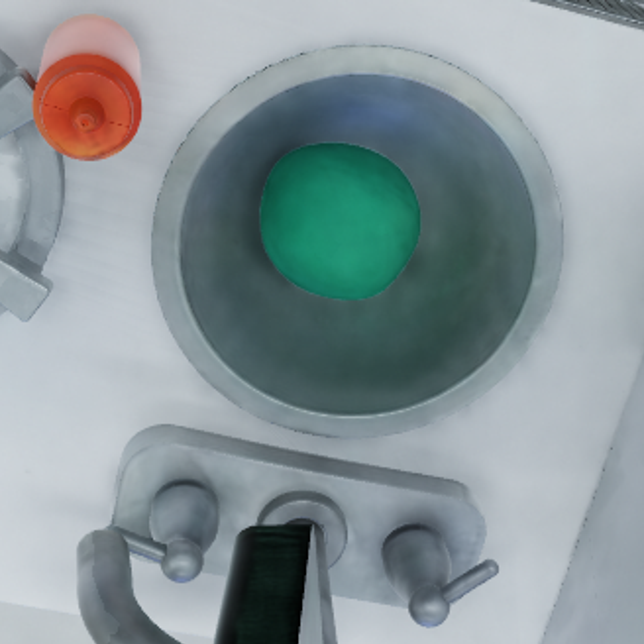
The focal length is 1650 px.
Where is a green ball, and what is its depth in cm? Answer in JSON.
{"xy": [354, 226], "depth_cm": 65.6}
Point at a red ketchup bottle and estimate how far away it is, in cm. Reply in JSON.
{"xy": [81, 107], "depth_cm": 52.0}
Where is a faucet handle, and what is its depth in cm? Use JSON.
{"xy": [185, 521], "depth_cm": 65.2}
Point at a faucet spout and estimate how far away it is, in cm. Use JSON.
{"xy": [112, 574], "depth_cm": 57.0}
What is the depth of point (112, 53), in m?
0.546
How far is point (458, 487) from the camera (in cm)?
70.3
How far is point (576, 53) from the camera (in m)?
0.634
